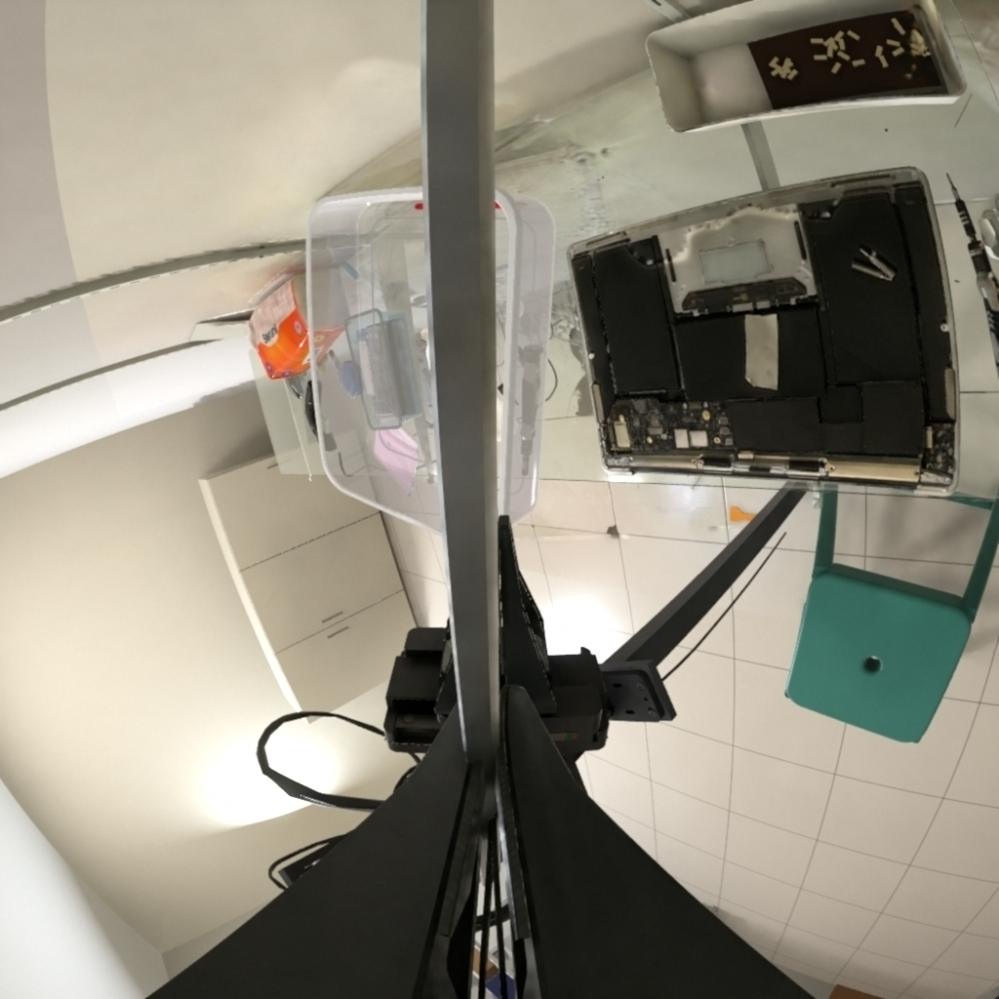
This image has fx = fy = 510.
| the open silver laptop at <684, 284> gripper-relative location | 6 inches right / 4 inches up / 12 inches forward |
| Up/down (gripper camera) from the gripper's centerline to the beige strip | up |
| the beige strip lateral displacement from the jaws | 7 inches right |
| fingertips to the opened laptop chassis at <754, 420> | 13 inches |
